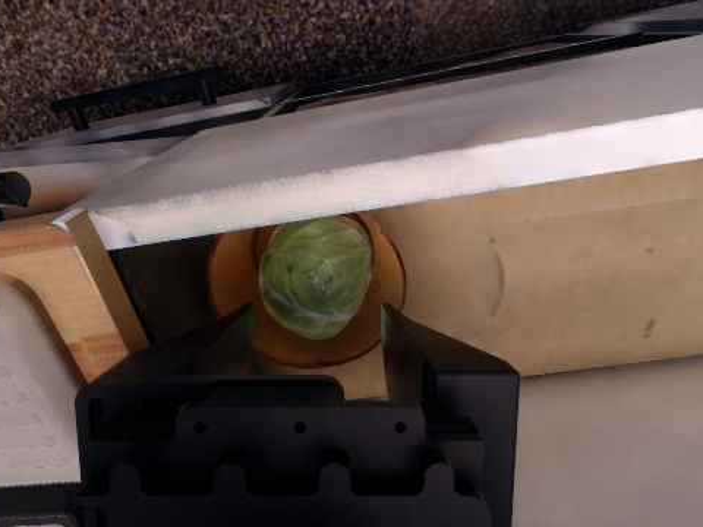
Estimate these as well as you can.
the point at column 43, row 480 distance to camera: 15.1 centimeters
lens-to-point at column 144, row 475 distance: 8.5 centimeters
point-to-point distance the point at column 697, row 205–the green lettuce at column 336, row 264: 16.6 centimeters
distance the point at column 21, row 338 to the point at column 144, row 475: 7.1 centimeters
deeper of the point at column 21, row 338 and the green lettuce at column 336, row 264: the green lettuce at column 336, row 264
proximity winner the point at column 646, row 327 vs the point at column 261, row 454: the point at column 261, row 454
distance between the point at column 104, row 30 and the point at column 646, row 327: 67.4 centimeters
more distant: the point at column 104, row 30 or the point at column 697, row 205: the point at column 104, row 30
